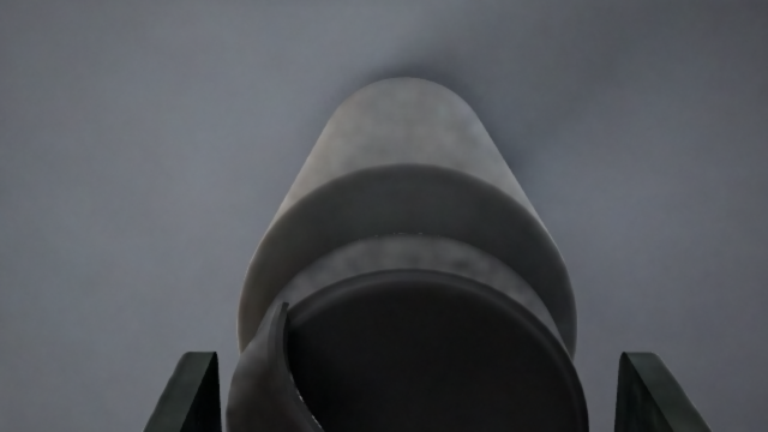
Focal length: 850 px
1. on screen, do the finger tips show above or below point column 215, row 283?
below
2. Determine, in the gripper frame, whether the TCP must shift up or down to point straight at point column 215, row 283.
down
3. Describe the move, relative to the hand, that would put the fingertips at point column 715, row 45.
right: 5.2 inches; up: 1.7 inches; forward: 8.4 inches
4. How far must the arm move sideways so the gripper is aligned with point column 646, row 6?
right: 4.0 inches
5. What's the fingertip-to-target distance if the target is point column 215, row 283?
9.3 inches
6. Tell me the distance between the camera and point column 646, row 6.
14.0 inches
